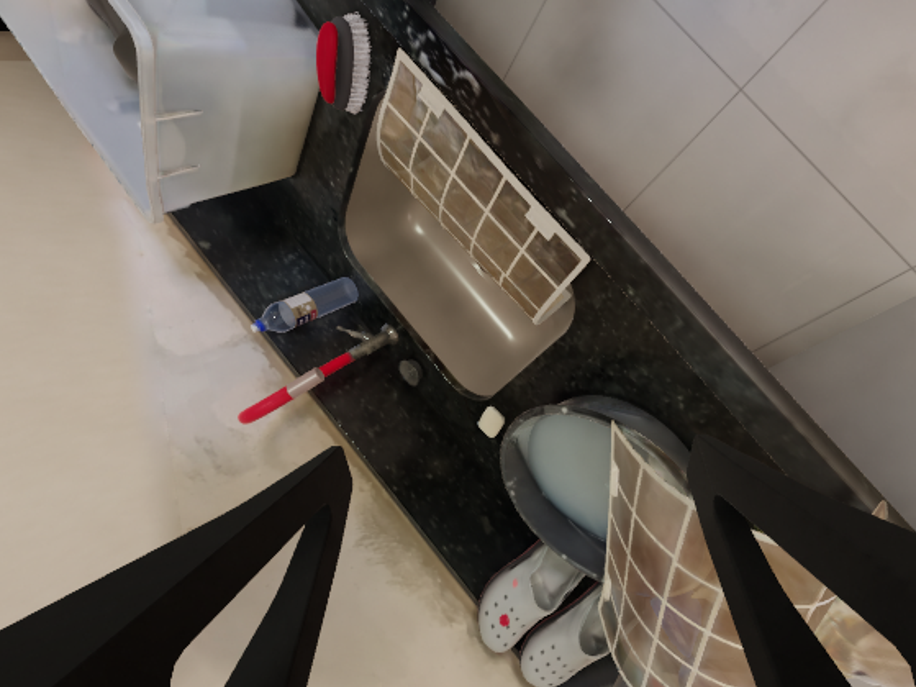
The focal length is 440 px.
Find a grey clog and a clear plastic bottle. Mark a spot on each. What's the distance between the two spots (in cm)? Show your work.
Grey clog: at (518, 609), depth: about 78.8 cm
Clear plastic bottle: at (333, 297), depth: about 92.4 cm
Gap in the image plane: about 68.7 cm
Depth gap = 92.4 - 78.8 = 13.6 cm
Straight-line distance = sqrt(gap in the image plane^2 + depth gap^2) = sqrt(68.7^2 + 13.6^2) = 70.0 cm
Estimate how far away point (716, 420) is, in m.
0.580
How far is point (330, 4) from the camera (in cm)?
66.7
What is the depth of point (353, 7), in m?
0.644
